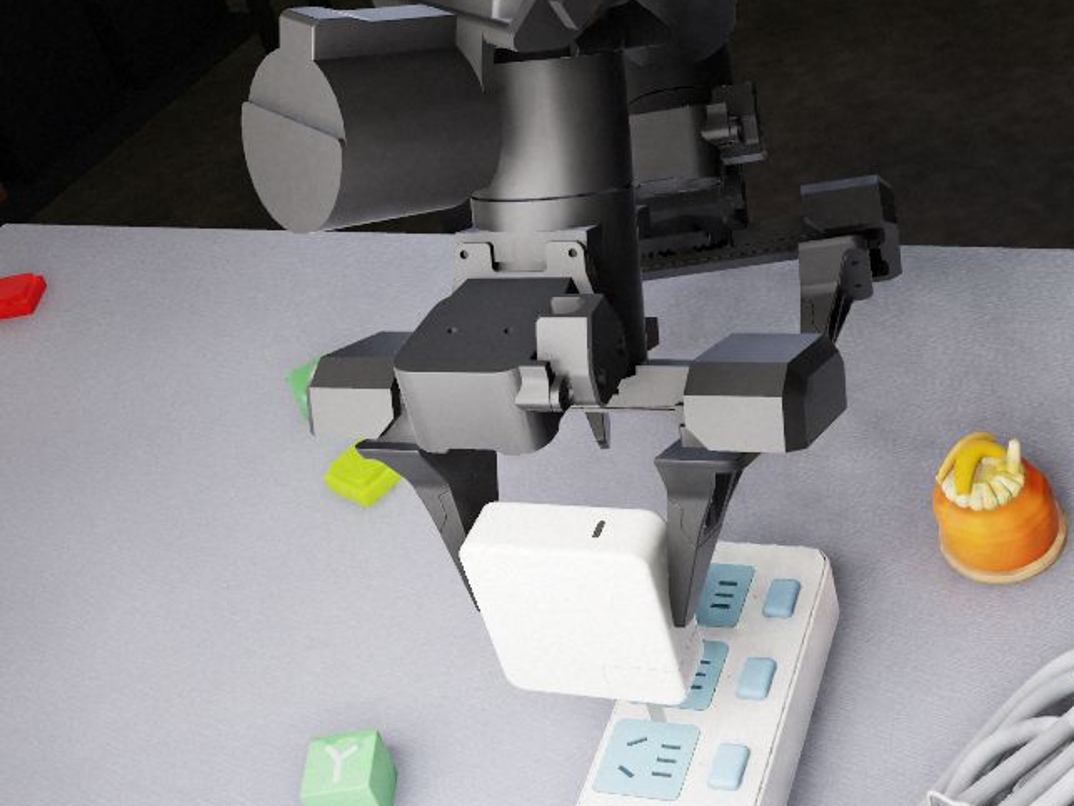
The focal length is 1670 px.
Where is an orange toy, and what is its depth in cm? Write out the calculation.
Pixel: (978, 521)
Edge pixels: (958, 442), (1027, 580)
Size in pixels = √((1027 − 958)² + (580 − 442)²) = 154 px
Actual size ≈ 6.4 cm
Distance from the camera = focal length × actual size ÷ size in pixels = 1670 × 6.4 ÷ 154 = 69.4 cm
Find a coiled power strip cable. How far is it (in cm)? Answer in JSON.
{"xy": [1073, 788], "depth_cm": 56.3}
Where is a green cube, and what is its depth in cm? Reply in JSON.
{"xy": [337, 805], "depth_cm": 66.5}
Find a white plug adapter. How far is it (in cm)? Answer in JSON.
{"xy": [594, 571], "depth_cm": 57.6}
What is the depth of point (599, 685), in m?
0.612
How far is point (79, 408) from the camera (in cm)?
98.0
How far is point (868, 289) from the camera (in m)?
0.753
